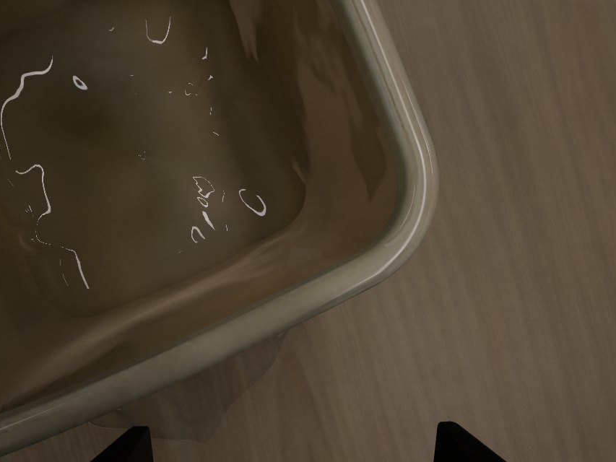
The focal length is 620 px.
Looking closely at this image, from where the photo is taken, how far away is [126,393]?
0.471 ft

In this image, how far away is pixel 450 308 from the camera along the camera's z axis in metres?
0.302

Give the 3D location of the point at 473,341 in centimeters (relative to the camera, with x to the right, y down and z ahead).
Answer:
(8.0, 5.3, 30.3)

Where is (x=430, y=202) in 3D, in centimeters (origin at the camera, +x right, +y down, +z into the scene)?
(2.9, -0.7, 14.9)

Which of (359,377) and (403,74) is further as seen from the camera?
(359,377)

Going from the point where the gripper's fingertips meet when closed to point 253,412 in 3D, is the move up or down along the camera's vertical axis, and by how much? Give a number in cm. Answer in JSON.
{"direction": "down", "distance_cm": 4.6}

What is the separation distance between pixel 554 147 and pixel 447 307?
0.311ft

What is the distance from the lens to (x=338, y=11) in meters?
0.154

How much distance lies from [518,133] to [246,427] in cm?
19.3

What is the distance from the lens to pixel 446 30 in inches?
12.04

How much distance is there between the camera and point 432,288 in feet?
0.991

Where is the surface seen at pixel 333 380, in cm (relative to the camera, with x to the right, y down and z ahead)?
(1.2, 7.1, 29.7)

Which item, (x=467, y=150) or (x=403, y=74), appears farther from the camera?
(x=467, y=150)

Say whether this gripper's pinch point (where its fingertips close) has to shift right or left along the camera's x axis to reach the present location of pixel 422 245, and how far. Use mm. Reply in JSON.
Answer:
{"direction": "right", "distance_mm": 57}

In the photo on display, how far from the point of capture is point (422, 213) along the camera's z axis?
0.487 feet

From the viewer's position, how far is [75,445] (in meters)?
0.286

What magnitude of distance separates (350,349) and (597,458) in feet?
0.435

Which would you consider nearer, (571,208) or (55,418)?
(55,418)

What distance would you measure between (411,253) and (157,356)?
0.065 metres

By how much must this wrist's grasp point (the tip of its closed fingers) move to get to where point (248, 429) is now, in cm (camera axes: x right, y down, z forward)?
(-2.6, 5.4, 18.2)

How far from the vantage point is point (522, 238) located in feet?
1.005

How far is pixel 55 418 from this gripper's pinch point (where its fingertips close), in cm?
6.4

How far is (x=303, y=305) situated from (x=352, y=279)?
0.043 ft

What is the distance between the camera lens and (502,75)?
12.11 inches

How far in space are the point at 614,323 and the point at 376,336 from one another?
0.118 meters
